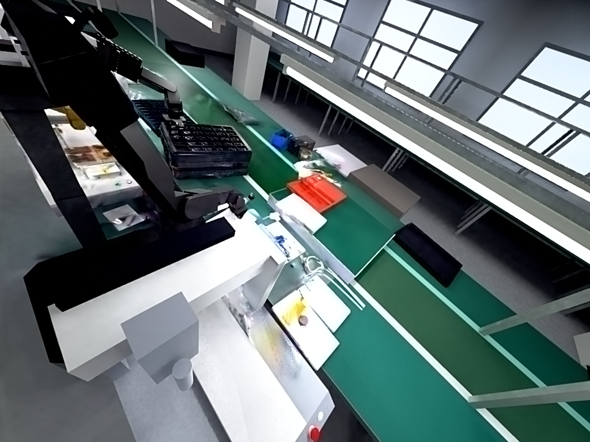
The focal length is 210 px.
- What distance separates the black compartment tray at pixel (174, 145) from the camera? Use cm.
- Around 115.6cm.
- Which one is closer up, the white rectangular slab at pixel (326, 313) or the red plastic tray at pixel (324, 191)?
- The white rectangular slab.
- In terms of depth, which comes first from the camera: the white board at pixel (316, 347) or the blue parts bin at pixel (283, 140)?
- The white board.
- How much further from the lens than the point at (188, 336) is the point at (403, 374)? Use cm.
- Around 47.6cm.
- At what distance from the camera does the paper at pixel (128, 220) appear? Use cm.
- Around 151.9cm.
